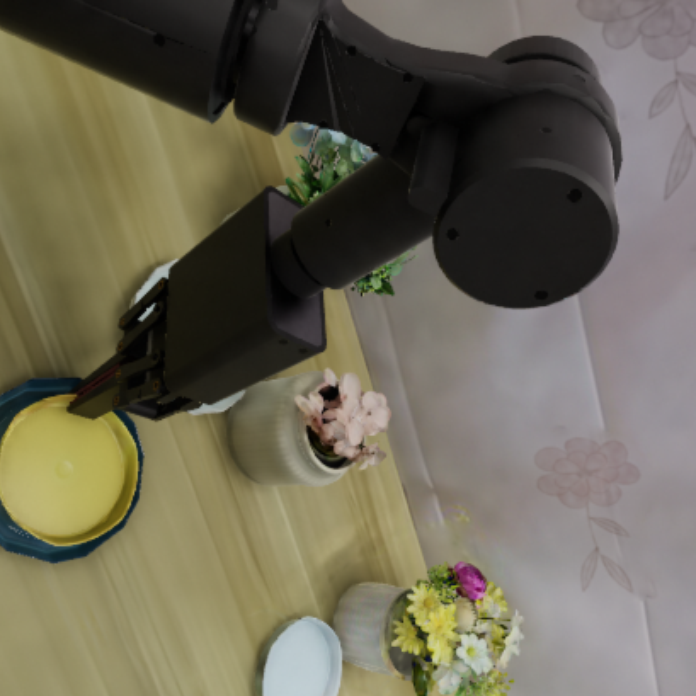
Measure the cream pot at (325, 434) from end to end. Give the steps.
Physical size: about 15.3 cm
Opposite edges: (228, 447), (391, 412)
Apparent size = sqrt((391 - 228)^2 + (447 - 412)^2) = 167 px
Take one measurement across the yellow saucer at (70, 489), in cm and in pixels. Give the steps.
Physical size: about 10.6 cm
Opposite edges: (2, 438), (130, 502)
Apparent size = sqrt((130 - 2)^2 + (502 - 438)^2) = 143 px
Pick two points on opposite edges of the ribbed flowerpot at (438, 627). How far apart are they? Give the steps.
Physical size: about 17.6 cm
Opposite edges: (347, 588), (510, 659)
Apparent size = sqrt((510 - 347)^2 + (659 - 588)^2) = 178 px
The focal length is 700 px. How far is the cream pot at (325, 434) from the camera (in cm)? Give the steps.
Depth = focal length * physical size / apparent size = 700 * 15.3 / 167 = 64.1 cm
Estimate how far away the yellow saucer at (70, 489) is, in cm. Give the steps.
Depth = focal length * physical size / apparent size = 700 * 10.6 / 143 = 51.9 cm
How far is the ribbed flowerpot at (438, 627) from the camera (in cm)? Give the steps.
Depth = focal length * physical size / apparent size = 700 * 17.6 / 178 = 69.2 cm
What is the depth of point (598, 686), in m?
0.772
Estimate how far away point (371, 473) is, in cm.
79.9
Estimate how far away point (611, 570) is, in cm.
72.3
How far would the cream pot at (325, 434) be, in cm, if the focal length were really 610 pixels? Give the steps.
Depth = focal length * physical size / apparent size = 610 * 15.3 / 167 = 55.9 cm
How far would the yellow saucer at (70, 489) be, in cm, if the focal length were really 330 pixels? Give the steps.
Depth = focal length * physical size / apparent size = 330 * 10.6 / 143 = 24.5 cm
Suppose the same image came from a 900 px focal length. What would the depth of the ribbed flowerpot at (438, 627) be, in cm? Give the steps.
Depth = focal length * physical size / apparent size = 900 * 17.6 / 178 = 89.0 cm
